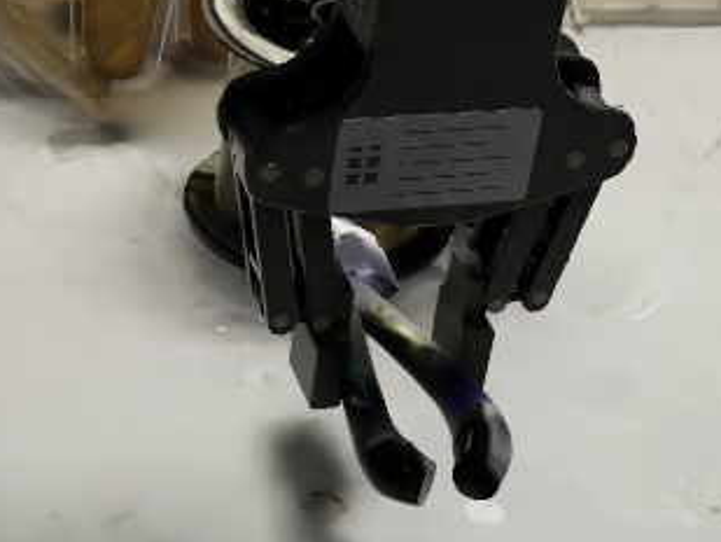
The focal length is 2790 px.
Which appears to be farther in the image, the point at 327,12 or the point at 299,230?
the point at 327,12

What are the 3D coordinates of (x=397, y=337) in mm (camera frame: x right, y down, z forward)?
(9, 15, 646)

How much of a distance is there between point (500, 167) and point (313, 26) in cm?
15.2

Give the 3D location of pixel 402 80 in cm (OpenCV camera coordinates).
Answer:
(0.9, -4.0, 58.2)

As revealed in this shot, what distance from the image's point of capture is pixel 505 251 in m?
0.63

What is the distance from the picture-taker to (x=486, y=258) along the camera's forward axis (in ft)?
2.11

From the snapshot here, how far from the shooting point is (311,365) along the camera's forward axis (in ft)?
2.07

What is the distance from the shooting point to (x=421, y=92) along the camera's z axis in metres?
0.59

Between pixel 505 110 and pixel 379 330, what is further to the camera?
pixel 379 330

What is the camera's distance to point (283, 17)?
756 millimetres

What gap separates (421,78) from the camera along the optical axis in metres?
0.58

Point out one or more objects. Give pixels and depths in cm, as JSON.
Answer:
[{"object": "small dark pliers", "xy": [472, 405], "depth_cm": 62.2}]

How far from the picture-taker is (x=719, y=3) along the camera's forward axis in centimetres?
89.6

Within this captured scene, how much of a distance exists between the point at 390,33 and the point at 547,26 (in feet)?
0.11

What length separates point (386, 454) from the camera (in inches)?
23.83

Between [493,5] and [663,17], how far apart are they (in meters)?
0.32

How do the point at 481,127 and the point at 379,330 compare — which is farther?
the point at 379,330

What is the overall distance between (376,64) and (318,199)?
0.113ft
